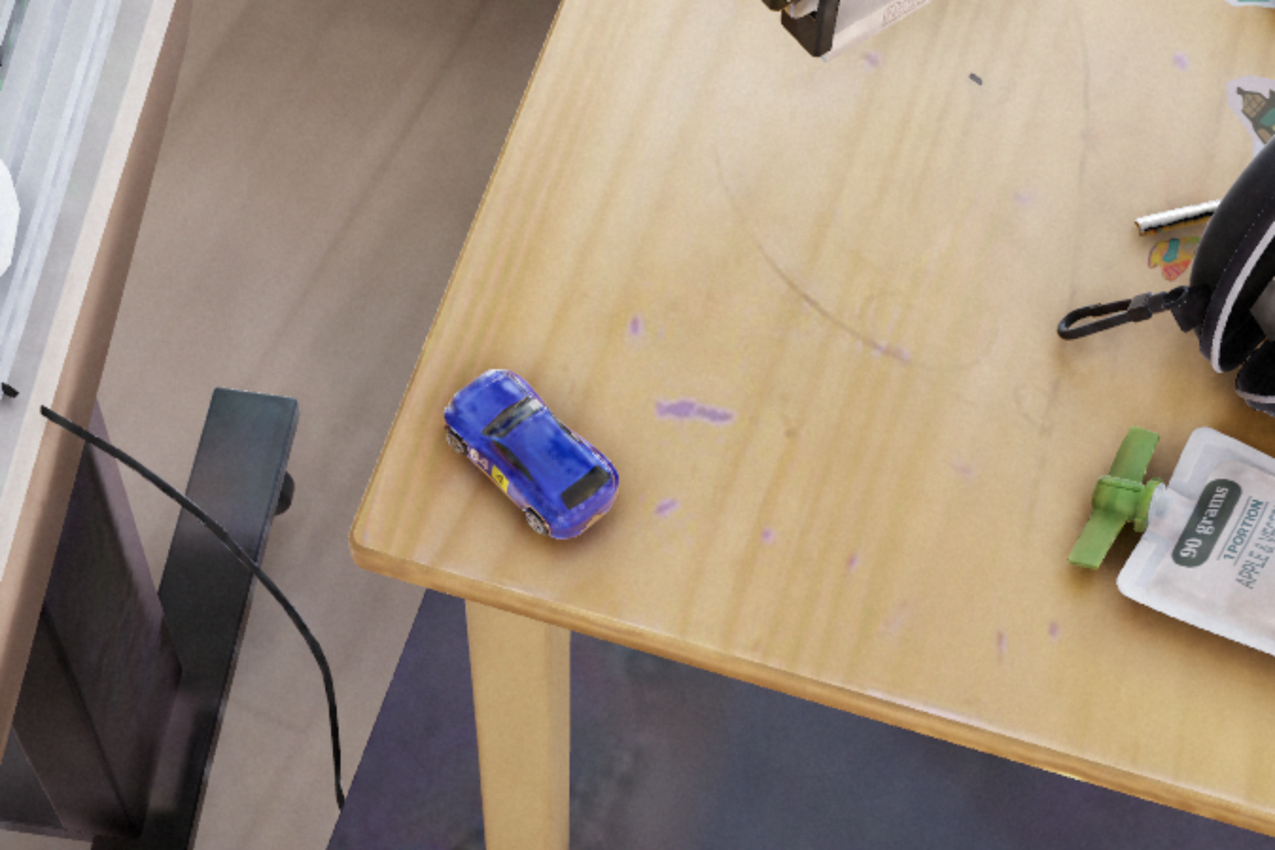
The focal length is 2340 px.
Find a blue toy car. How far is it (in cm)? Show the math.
Location: (566, 481)
Edges: (463, 386), (597, 520)
Size in pixels = sqrt((597 - 463)^2 + (520 - 386)^2) = 190 px
True size: about 6.7 cm
Distance = focal length * true size / size in pixels = 2340 * 6.7 / 190 = 82.5 cm
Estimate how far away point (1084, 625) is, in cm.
81.0
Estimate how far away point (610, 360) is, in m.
0.840
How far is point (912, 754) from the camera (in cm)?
136.1
